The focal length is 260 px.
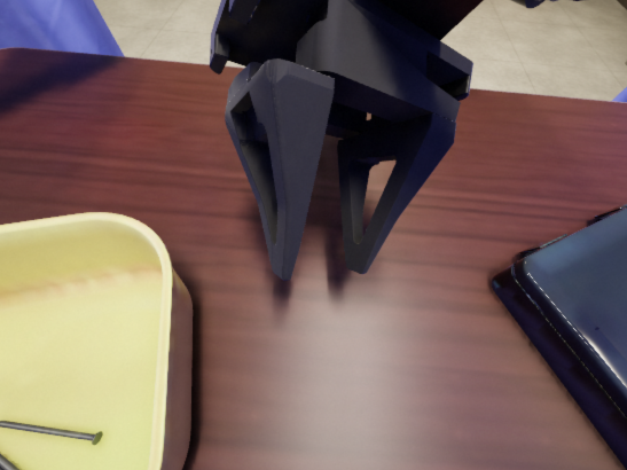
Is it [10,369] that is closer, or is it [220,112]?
[10,369]

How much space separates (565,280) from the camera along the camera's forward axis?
0.536 ft

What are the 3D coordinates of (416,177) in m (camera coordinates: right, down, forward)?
(0.046, -0.026, 0.113)

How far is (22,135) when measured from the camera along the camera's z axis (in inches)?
10.99

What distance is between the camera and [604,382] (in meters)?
0.142

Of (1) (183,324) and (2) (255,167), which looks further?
(1) (183,324)

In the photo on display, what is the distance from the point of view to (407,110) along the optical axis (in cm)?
10.2

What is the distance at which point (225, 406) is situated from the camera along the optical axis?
0.170 m

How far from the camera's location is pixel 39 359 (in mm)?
181

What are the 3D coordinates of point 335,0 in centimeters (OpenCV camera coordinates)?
(0.7, -6.9, 7.5)

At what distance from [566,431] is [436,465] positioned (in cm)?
8.8

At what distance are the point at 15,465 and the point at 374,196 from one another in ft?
0.933

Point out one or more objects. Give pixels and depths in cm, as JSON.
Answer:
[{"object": "yellow tray", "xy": [84, 326], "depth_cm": 19.0}]

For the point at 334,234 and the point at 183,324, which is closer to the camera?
the point at 183,324

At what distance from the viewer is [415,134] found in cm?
10.7

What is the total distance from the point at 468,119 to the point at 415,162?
0.253 m

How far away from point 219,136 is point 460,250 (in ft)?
0.844

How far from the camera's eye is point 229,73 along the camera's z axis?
0.330 meters
